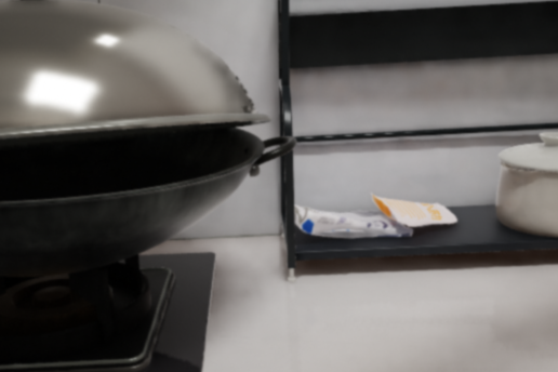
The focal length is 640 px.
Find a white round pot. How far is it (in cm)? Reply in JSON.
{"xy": [525, 206], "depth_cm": 77.1}
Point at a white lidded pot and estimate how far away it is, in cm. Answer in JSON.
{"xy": [557, 158], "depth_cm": 75.1}
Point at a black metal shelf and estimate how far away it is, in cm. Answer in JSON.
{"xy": [432, 27], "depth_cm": 84.6}
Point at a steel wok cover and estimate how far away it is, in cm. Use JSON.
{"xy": [28, 77], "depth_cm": 41.9}
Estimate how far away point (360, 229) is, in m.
0.788
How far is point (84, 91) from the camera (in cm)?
42.6
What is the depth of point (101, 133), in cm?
79.4
